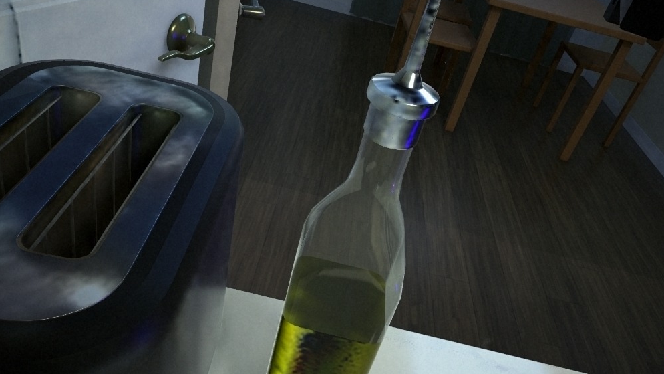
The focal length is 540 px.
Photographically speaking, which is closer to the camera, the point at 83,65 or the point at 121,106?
the point at 121,106

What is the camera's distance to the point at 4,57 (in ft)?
1.86

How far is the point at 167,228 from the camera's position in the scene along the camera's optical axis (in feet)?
0.76

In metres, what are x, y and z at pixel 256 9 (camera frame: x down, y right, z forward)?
(-0.326, -0.138, 0.987)

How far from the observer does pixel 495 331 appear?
1.81 metres

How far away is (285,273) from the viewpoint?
1810mm

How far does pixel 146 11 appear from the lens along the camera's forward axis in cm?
74.0

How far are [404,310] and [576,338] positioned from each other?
2.058 ft

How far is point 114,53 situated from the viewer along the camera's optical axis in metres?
0.72

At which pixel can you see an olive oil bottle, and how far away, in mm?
(341,232), 257 mm

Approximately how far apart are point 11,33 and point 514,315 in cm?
176.8

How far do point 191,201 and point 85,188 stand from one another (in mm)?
57

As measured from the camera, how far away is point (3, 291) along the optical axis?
185 mm

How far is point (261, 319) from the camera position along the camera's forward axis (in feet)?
1.46

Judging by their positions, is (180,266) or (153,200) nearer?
(180,266)

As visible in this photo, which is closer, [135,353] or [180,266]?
[135,353]

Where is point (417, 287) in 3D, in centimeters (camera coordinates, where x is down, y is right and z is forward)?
(35.5, 30.2, 190.3)

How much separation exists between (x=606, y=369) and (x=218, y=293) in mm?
1821
